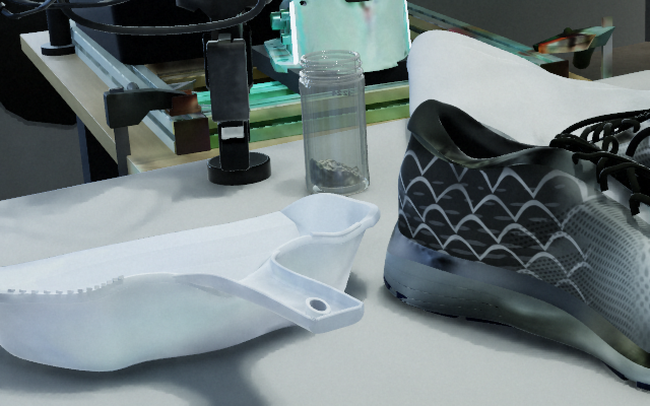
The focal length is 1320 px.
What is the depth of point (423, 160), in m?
0.734
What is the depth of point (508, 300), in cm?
70.9
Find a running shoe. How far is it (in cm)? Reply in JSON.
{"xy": [461, 231], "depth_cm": 71.6}
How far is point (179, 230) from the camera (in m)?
0.911
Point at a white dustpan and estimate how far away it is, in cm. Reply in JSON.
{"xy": [224, 292], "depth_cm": 65.1}
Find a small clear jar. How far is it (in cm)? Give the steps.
Position in the image: (343, 142)
Opposite edges: (302, 124), (365, 121)
Size in pixels = √((365 − 302)² + (124 − 121)²) = 63 px
Actual size ≈ 4.6 cm
Distance from the camera = focal length × actual size / size in pixels = 1320 × 4.6 / 63 = 96.4 cm
